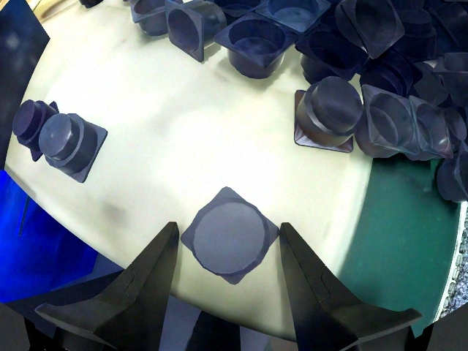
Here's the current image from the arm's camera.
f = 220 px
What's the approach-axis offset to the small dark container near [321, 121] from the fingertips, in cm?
3.7
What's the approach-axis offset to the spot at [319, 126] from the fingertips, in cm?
3.6
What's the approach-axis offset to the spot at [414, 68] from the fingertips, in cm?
5.5
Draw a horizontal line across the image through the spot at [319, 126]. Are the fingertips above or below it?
Below.
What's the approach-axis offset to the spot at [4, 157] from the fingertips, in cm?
4.3
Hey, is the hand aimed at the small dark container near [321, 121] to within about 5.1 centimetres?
No.
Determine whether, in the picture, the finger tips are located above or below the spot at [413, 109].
Below.
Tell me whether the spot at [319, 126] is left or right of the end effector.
right
